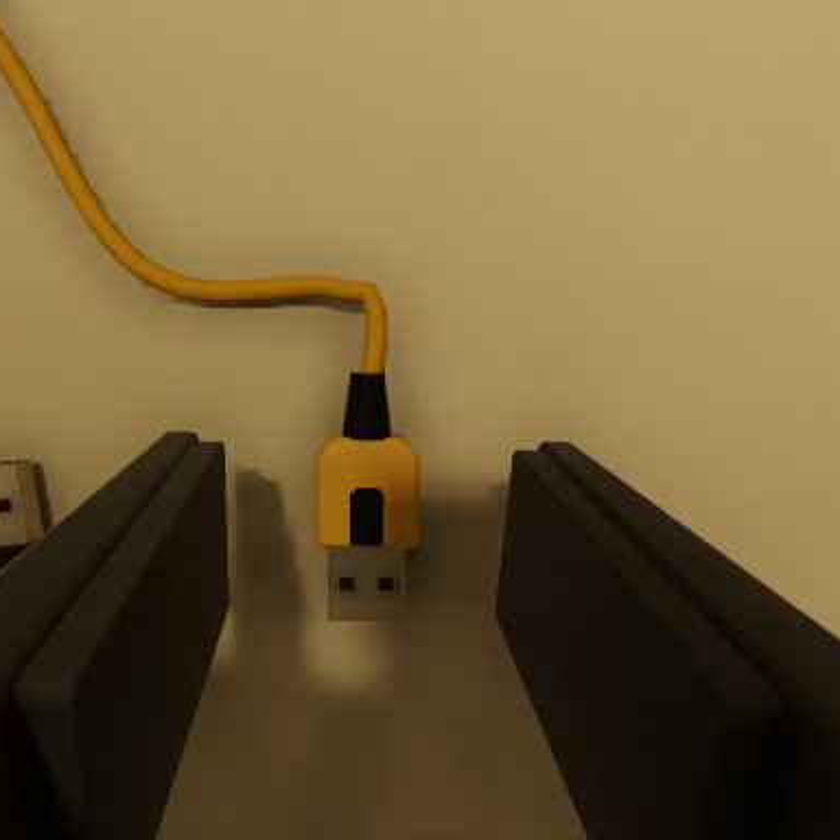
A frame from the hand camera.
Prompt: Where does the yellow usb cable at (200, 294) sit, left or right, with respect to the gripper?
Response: left

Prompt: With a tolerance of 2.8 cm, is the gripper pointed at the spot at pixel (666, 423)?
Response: No.

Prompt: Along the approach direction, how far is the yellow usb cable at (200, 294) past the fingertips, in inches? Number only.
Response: 1.0

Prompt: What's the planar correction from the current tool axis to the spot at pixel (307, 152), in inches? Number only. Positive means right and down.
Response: (-0.3, -1.9)

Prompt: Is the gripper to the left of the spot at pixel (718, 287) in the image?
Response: Yes.

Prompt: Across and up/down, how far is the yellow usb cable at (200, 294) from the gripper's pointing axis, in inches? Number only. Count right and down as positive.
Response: (-1.0, -1.0)

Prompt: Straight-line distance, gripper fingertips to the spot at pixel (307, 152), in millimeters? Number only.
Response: 58

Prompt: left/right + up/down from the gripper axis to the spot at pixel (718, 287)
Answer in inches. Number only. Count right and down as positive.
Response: (2.2, -1.1)

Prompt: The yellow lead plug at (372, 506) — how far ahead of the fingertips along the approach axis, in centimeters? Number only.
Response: 1.7

